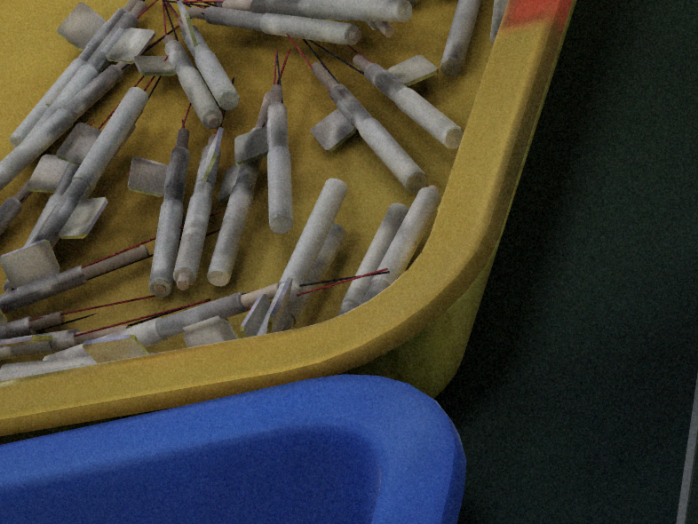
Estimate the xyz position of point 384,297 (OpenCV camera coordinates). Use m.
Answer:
(0.007, 0.006, 0.623)

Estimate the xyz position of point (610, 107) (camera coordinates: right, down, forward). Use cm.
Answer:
(5.5, -3.3, 71.0)

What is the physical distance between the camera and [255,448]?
1.997 ft

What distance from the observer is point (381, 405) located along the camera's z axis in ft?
1.965

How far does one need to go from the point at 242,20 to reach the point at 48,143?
0.053m

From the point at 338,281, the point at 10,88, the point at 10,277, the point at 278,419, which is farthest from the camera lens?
the point at 10,88

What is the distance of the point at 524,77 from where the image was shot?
66.4 centimetres

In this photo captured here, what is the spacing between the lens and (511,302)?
2.192 feet

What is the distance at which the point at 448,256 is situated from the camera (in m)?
0.625

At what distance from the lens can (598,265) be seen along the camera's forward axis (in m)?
0.666

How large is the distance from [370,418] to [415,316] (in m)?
0.027

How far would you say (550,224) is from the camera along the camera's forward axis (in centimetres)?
68.5

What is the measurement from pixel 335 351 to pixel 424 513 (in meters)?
0.056

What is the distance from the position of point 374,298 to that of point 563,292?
55mm

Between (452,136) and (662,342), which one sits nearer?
(662,342)

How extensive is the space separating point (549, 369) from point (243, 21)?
0.534 ft

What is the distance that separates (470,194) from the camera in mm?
639

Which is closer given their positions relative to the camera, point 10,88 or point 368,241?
point 368,241

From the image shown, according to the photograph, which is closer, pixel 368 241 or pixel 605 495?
pixel 605 495

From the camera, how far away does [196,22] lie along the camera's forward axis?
80.4 cm

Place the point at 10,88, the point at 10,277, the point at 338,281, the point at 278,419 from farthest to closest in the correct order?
the point at 10,88
the point at 10,277
the point at 338,281
the point at 278,419

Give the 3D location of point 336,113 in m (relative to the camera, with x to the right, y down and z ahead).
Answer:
(-0.003, -0.032, 0.738)
